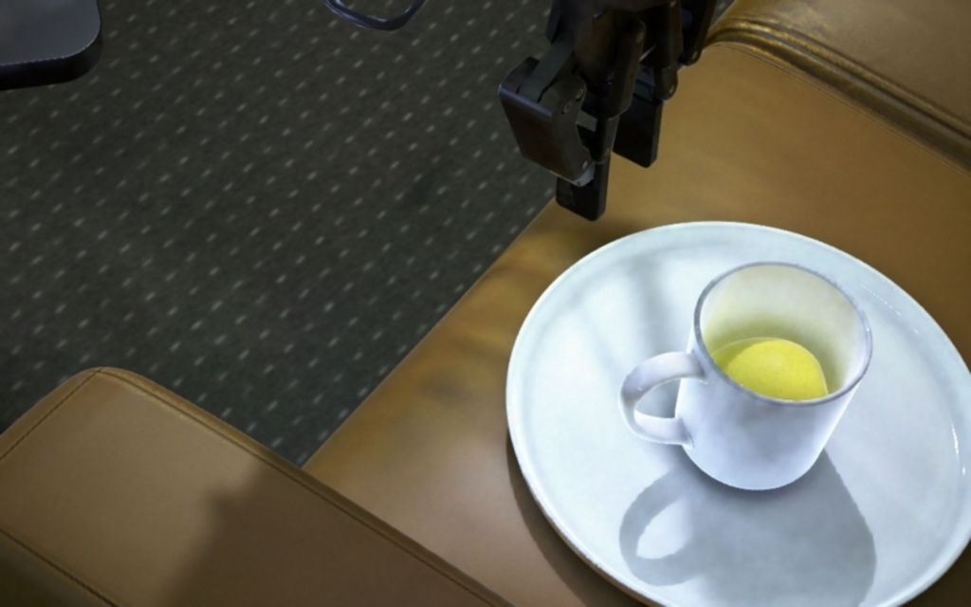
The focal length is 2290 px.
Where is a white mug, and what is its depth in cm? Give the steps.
Pixel: (750, 452)
Opposite edges: (695, 463), (807, 266)
Size in pixels = √((807 − 695)² + (463 − 266)²) = 227 px
Physical size ≈ 12.0 cm
Depth = focal length × physical size ÷ size in pixels = 2290 × 12.0 ÷ 227 = 121.1 cm
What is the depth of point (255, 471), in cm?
95.2
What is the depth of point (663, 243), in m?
1.307
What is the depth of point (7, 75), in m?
1.044
